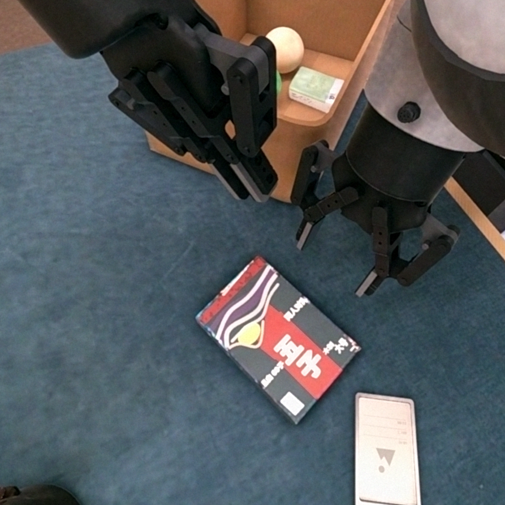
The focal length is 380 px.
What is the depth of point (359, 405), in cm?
35.8
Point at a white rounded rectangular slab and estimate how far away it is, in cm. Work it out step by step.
Location: (398, 475)
Opposite edges: (355, 450), (416, 450)
Size in the image = 416 − 355 = 61 px
Actual size ≈ 5.6 cm
Distance = focal length × actual size ÷ size in the image = 380 × 5.6 ÷ 61 = 34.9 cm
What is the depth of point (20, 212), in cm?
45.1
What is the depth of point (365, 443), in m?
0.342
